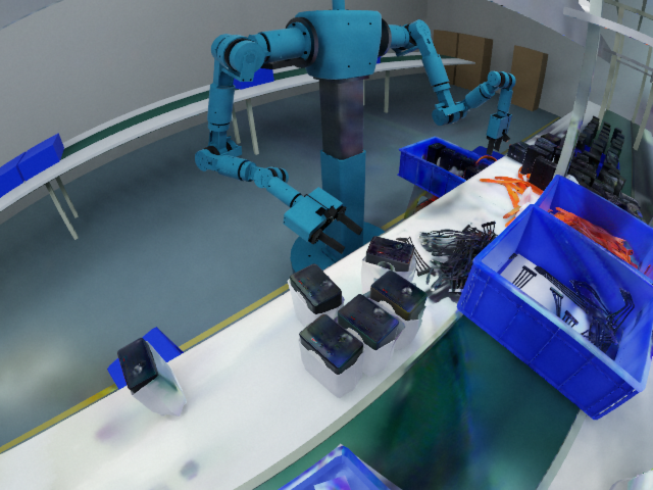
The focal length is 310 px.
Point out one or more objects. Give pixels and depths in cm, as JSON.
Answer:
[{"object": "blue bin", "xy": [411, 160], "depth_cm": 167.2}, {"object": "metal post", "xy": [581, 108], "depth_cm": 78.9}, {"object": "sleeved black power box", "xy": [135, 365], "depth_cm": 48.9}, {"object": "power bank", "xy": [390, 291], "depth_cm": 61.5}]

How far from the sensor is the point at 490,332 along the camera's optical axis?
0.662 m

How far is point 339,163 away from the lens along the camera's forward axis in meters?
1.166

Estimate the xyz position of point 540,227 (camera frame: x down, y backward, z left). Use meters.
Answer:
(-0.053, -0.766, -0.630)

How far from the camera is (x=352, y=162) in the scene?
1.191m

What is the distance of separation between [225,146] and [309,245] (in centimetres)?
76.7

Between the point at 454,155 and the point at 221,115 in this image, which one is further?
the point at 454,155

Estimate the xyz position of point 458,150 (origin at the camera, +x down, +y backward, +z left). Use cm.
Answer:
(-58.3, -174.3, -81.7)

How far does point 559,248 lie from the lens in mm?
732

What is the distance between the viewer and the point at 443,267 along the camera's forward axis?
808 millimetres

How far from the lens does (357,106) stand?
1.064 metres

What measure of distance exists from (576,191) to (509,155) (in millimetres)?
563

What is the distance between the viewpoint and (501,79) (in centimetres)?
85.8

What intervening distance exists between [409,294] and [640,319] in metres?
0.695

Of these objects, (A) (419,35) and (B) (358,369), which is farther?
(A) (419,35)

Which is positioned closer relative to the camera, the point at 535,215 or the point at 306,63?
the point at 535,215

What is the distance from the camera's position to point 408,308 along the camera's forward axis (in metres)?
0.579

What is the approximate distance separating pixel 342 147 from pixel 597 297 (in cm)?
100.6
